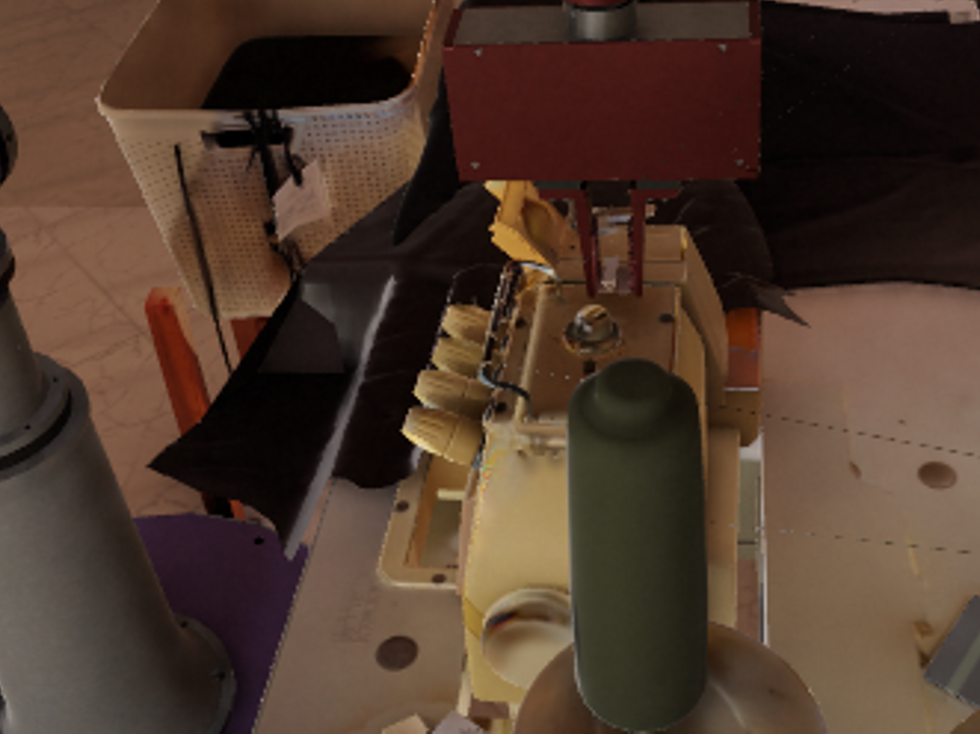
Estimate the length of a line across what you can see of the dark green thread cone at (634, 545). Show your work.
Actual span: about 5.1 cm
Endpoints: (568, 547), (707, 543)
Span in the image = sqrt((707 - 568)^2 + (547 - 543)^2) = 139 px
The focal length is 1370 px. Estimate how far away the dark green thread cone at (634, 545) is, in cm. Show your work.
Depth = focal length * actual span / span in the image = 1370 * 5.1 / 139 = 50.3 cm
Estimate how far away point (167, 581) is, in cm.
157.1
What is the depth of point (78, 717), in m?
1.298
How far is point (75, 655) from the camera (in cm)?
125.6
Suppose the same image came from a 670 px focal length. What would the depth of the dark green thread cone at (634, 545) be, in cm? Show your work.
Depth = focal length * actual span / span in the image = 670 * 5.1 / 139 = 24.6 cm
